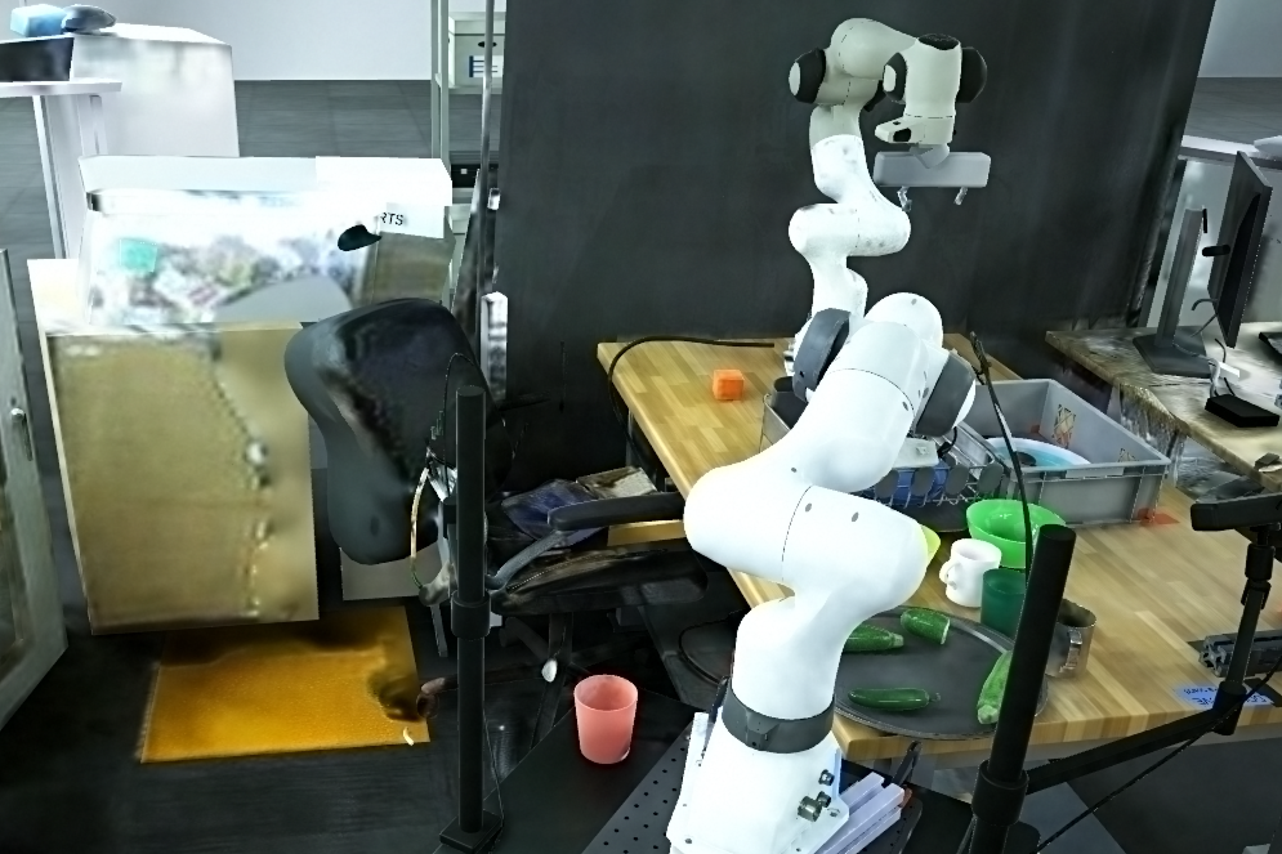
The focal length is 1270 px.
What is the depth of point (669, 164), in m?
2.90
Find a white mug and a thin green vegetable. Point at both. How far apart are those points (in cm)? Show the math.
White mug: pixel (968, 584), depth ≈ 195.0 cm
Thin green vegetable: pixel (905, 701), depth ≈ 170.2 cm
Gap across the image ≈ 21.7 cm
Depth gap = 195.0 − 170.2 = 24.8 cm
Total distance = √(gap across the image² + depth gap²) = √(21.7² + 24.8²) = 33.0 cm
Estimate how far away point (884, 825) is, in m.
1.47
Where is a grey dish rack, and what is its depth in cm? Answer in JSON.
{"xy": [966, 445], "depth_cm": 228.3}
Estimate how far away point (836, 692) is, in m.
1.75
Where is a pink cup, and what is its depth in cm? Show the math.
Position in the image: (613, 707)
Opposite edges: (606, 674), (606, 763)
Size in the image = 763 − 674 = 89 px
True size ≈ 11.1 cm
Depth = focal length × true size ÷ size in the image = 1270 × 11.1 ÷ 89 = 158.4 cm
